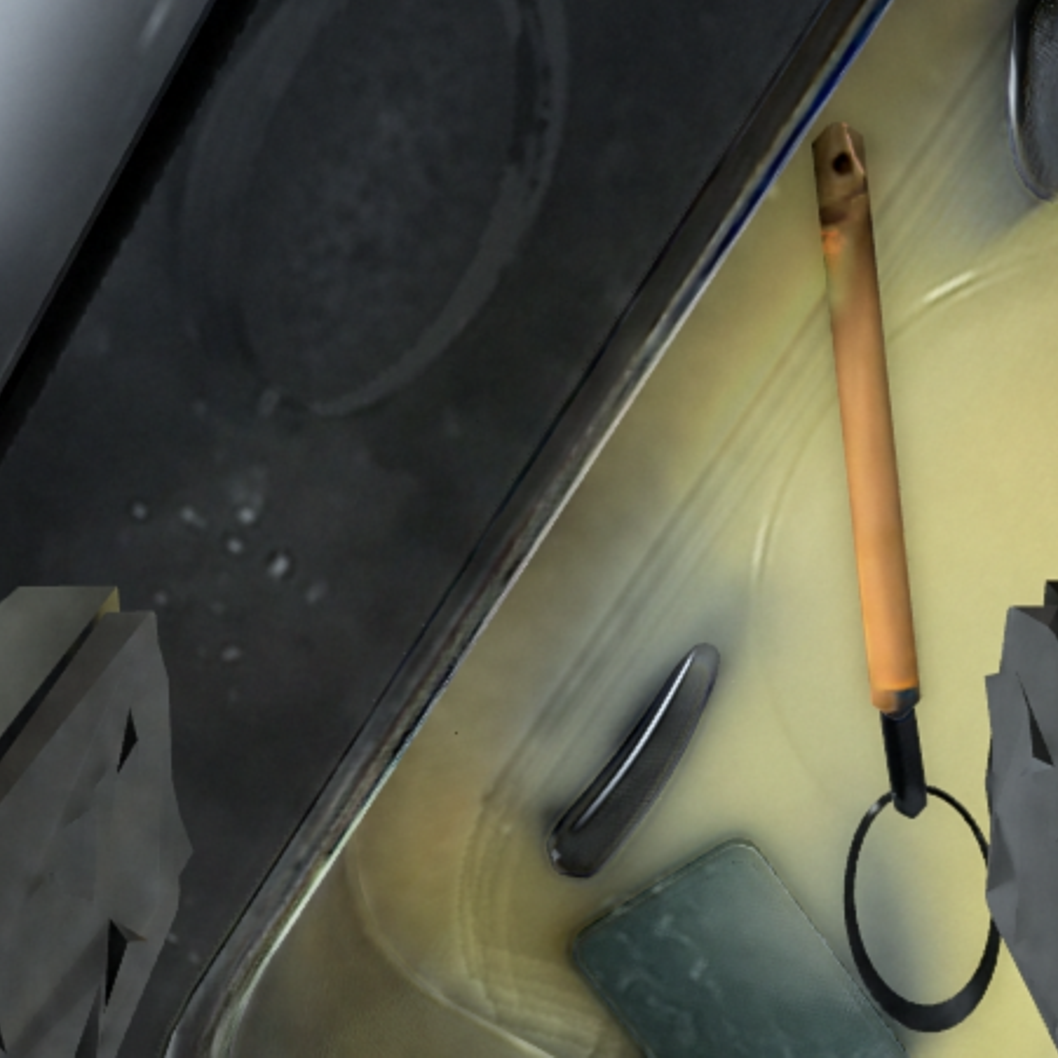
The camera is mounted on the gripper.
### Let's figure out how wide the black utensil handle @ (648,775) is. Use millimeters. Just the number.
19

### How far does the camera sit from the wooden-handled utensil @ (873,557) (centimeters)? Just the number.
47.0

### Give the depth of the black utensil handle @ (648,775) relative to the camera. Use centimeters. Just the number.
49.1

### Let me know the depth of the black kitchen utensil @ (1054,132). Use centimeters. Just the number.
43.8

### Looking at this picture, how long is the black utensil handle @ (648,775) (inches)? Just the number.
3.4

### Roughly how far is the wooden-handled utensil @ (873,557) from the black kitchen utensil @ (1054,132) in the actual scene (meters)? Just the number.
0.131

